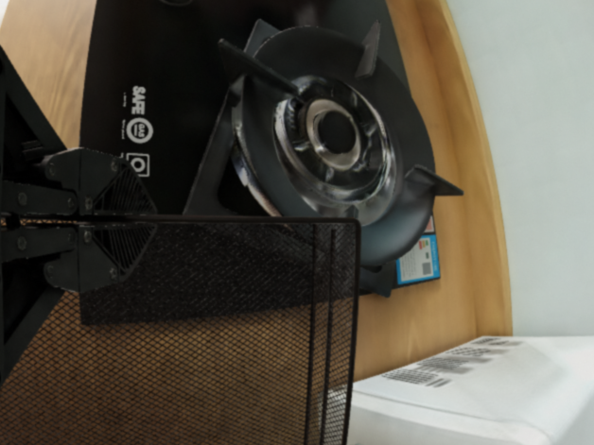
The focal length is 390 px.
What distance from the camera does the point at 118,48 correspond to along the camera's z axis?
28.8 cm

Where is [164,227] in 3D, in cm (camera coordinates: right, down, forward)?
(-7.5, 0.3, 21.0)

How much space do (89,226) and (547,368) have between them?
1.227ft

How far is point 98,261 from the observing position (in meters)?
0.133

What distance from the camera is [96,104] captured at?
0.272 meters

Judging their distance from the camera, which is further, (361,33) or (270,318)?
(361,33)

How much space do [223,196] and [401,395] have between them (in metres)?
0.231

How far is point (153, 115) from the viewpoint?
299mm

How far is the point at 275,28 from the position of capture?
0.378 metres

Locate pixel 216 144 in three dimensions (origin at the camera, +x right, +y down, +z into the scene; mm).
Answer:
(-68, -66, 316)

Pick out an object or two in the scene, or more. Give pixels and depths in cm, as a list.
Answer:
- stove fixture (316, 48): 35.4 cm

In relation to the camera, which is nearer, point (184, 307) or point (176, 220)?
point (176, 220)

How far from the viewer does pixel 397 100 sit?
409mm

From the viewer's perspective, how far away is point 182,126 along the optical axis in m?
0.311

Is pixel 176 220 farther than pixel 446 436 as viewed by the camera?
No

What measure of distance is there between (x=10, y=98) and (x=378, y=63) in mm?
382

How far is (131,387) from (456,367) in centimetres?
31.1

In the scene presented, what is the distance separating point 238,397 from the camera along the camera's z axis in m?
0.237
